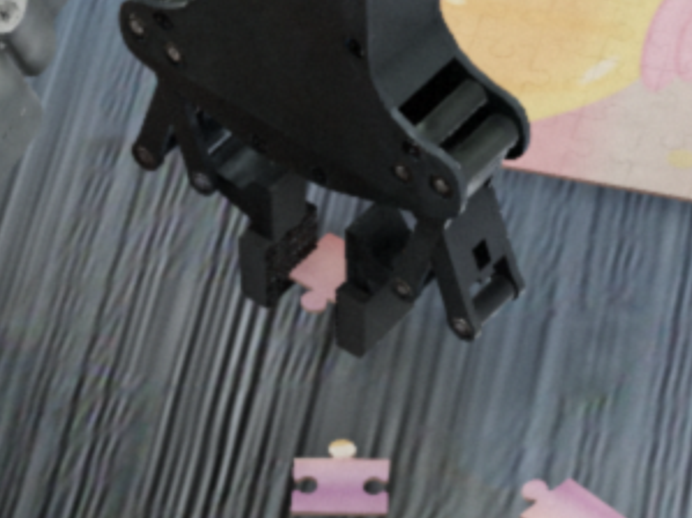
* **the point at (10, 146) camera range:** 91.0 centimeters
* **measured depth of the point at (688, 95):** 116.2 centimeters
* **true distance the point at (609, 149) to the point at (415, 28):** 14.9 centimeters
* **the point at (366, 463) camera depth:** 108.1 centimeters
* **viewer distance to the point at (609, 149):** 115.0 centimeters
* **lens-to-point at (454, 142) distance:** 102.0 centimeters
